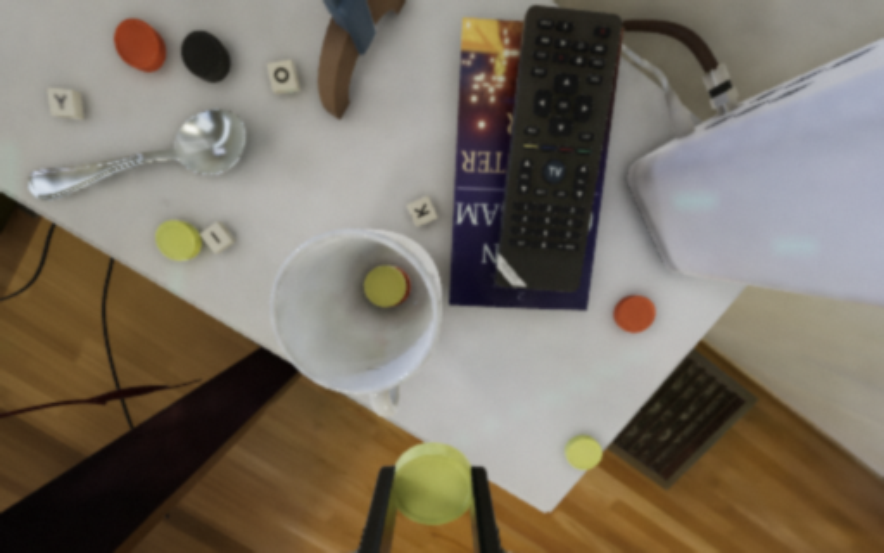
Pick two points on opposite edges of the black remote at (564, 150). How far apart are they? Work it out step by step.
Real span ~ 5.5 cm
Endpoints: (509, 144), (600, 154)
Apparent span = sqrt((600 - 509)**2 + (154 - 144)**2) = 92 px
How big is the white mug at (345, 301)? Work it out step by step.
Real span ~ 8.1 cm
Endpoints: (281, 268), (434, 348)
Apparent span = sqrt((434 - 281)**2 + (348 - 268)**2) = 173 px
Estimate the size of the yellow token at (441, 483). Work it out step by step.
Real span ~ 2.9 cm
Endpoints: (395, 483), (471, 483)
Apparent span = 471 - 395 = 76 px
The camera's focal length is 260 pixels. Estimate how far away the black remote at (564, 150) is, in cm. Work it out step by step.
Depth = focal length * real span / apparent span = 260 * 5.5 / 92 = 15.5 cm
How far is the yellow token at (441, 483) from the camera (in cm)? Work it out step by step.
Depth = focal length * real span / apparent span = 260 * 2.9 / 76 = 9.9 cm
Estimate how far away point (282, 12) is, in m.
0.19
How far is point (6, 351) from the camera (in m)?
0.90
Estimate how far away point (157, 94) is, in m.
0.20
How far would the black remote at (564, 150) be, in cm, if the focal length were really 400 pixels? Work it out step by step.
Depth = focal length * real span / apparent span = 400 * 5.5 / 92 = 23.9 cm
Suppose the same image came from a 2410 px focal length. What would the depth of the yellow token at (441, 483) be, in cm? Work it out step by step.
Depth = focal length * real span / apparent span = 2410 * 2.9 / 76 = 92.0 cm
